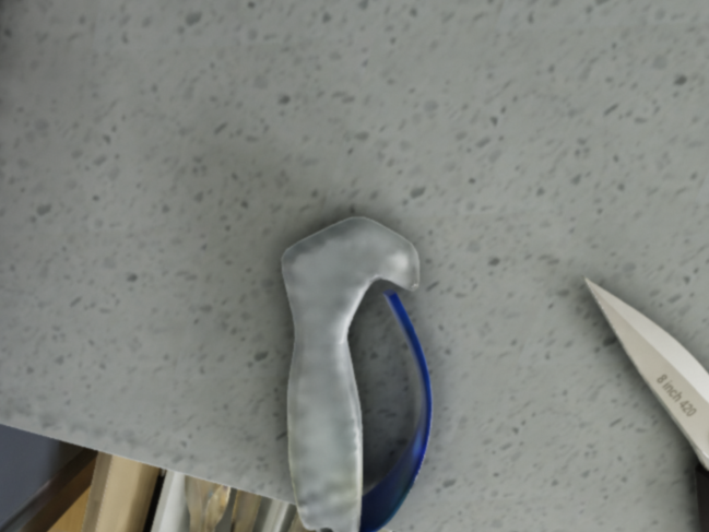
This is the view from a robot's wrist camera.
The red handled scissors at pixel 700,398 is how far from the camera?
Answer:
144 mm.
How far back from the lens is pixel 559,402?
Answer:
153 mm.
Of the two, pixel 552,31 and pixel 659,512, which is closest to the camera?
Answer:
Pixel 552,31.
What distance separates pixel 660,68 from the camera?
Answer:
135 mm.
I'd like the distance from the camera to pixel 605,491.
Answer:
160 mm.
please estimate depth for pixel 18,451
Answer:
202 mm.
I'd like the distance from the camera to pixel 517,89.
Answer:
135 mm.
